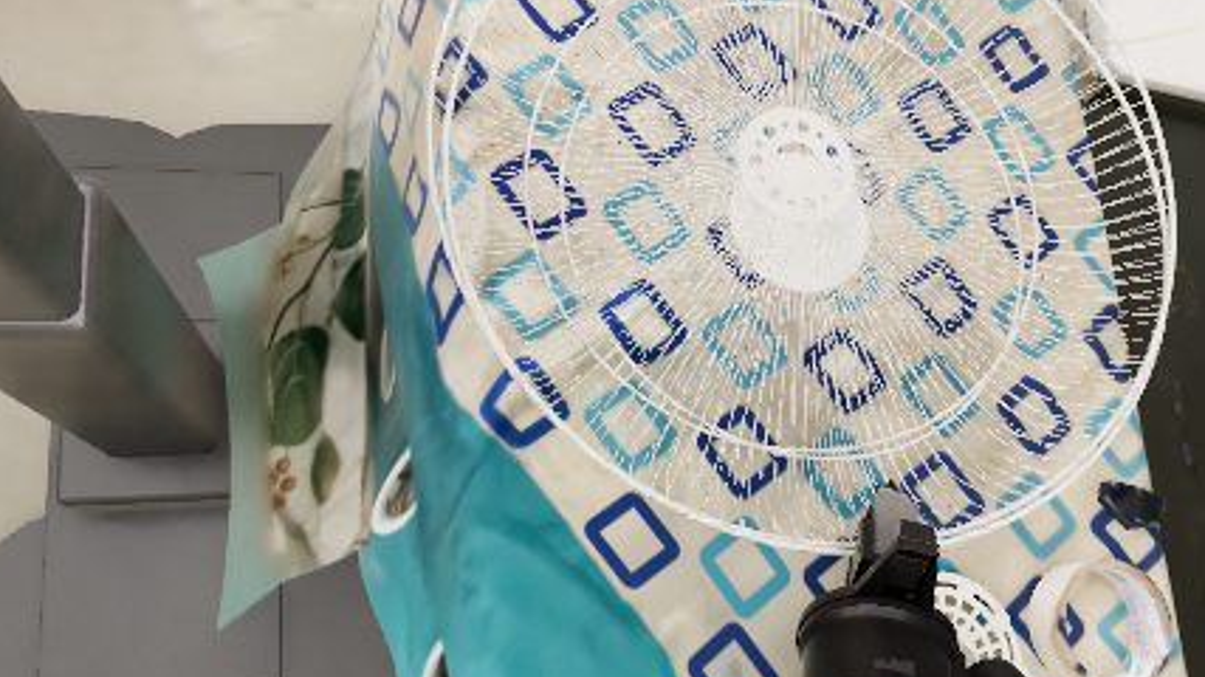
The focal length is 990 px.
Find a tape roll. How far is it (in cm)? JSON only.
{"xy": [1121, 574], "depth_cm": 64.8}
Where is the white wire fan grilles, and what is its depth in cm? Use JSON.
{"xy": [788, 193], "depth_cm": 62.9}
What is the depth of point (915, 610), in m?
0.475
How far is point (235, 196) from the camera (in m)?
1.286
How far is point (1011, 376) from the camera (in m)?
0.683
